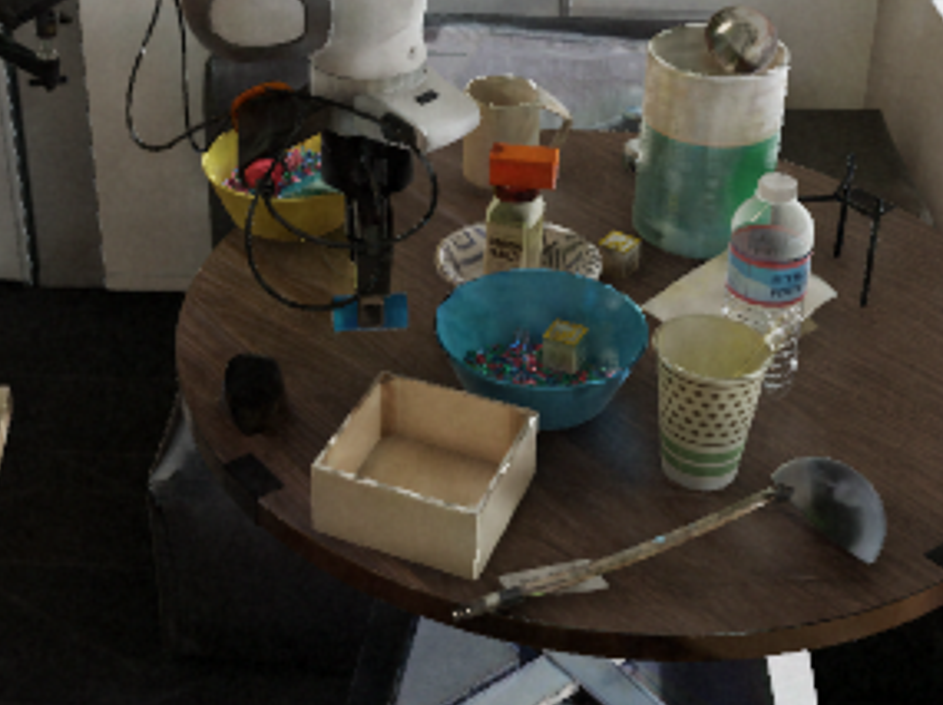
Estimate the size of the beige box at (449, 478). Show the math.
True size ≈ 15.2 cm
Opposite edges: (328, 440), (519, 500)
Apparent size = √((519 − 328)² + (500 − 440)²) = 200 px
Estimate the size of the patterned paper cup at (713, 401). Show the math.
True size ≈ 13.4 cm
Opposite edges: (713, 314), (713, 489)
Apparent size = 489 − 314 = 175 px
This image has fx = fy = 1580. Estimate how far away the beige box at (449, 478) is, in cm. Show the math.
Depth = focal length × true size / apparent size = 1580 × 15.2 / 200 = 120.1 cm
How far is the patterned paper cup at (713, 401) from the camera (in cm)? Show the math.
Depth = focal length × true size / apparent size = 1580 × 13.4 / 175 = 121.0 cm
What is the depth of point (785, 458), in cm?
124.9
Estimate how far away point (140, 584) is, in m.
2.604
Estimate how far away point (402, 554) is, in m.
1.159
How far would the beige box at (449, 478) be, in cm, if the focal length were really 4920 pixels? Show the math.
Depth = focal length × true size / apparent size = 4920 × 15.2 / 200 = 373.9 cm
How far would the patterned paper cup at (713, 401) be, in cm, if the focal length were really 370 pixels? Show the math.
Depth = focal length × true size / apparent size = 370 × 13.4 / 175 = 28.3 cm
